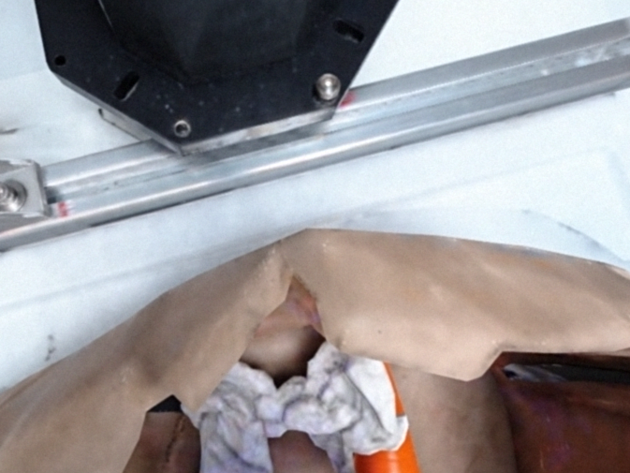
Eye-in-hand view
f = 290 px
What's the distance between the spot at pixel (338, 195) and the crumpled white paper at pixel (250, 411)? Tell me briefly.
Around 109 mm.
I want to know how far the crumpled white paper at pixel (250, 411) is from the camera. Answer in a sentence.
It's roughly 109 mm from the lens.
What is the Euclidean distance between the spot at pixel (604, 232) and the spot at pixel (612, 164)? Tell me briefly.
About 37 mm apart.
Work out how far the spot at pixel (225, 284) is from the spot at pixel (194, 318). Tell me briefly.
11 mm
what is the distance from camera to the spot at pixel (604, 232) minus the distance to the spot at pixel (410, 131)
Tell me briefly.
About 27 mm further away.
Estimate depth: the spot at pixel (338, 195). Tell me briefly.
Somewhere near 156 mm.
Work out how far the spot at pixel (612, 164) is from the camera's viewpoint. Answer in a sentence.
The spot at pixel (612, 164) sits about 192 mm away.
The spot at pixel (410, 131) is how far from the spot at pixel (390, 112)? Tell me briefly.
Best guess: 18 mm.
